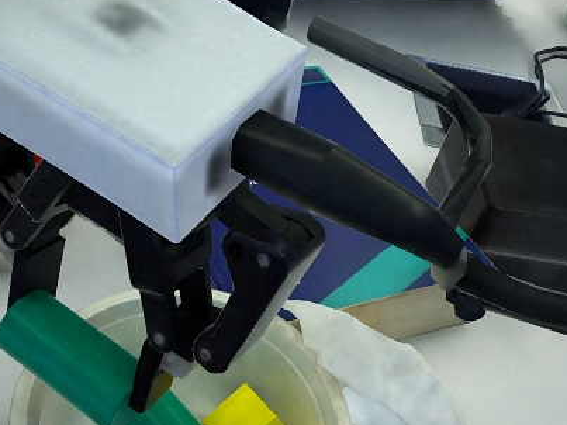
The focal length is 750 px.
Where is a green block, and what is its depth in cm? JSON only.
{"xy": [37, 318], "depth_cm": 29.3}
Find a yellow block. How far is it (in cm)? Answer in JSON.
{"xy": [245, 421], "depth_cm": 35.9}
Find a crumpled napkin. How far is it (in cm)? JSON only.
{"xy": [400, 422], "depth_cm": 42.9}
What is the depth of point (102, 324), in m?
0.373
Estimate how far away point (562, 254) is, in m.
0.513
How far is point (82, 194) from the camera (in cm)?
25.6
